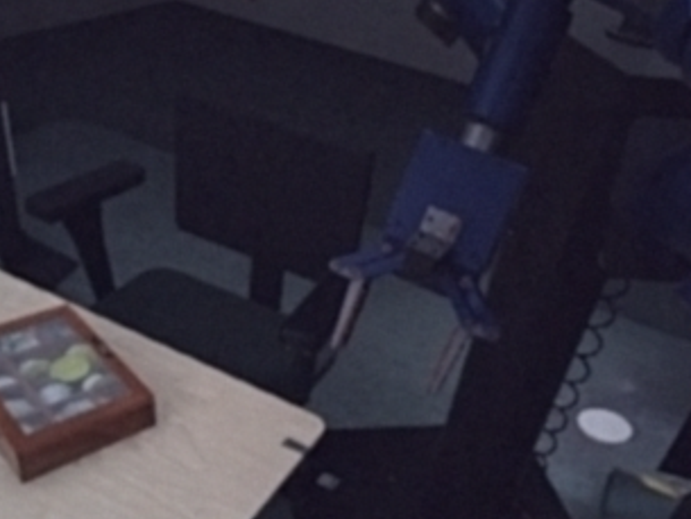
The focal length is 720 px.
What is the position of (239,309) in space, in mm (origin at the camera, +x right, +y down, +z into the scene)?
(-228, 108, 1547)

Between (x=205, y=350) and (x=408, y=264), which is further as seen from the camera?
(x=205, y=350)

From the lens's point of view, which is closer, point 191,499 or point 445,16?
point 191,499

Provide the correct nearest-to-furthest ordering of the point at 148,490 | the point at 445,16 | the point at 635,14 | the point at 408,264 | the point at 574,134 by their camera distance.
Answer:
the point at 635,14, the point at 408,264, the point at 574,134, the point at 148,490, the point at 445,16

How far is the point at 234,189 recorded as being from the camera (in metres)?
1.508

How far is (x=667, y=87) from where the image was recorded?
2.547 feet

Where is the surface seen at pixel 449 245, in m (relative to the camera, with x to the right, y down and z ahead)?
(0.075, -0.009, 0.527)

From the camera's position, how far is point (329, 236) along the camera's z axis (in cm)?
145.2

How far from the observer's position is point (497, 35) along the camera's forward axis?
53.6 cm

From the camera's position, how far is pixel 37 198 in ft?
4.385

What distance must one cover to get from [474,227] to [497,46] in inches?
4.96

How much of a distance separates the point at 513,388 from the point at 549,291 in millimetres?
176

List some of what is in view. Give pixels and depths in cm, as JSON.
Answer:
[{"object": "brown wooden compartment box", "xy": [23, 397], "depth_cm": 94.5}]

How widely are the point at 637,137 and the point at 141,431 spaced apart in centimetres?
72.9

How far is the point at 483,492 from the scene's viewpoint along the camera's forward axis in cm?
119.1

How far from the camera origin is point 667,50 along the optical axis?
1.351 feet

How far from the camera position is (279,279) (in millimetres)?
1614

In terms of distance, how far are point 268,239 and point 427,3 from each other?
0.550 meters
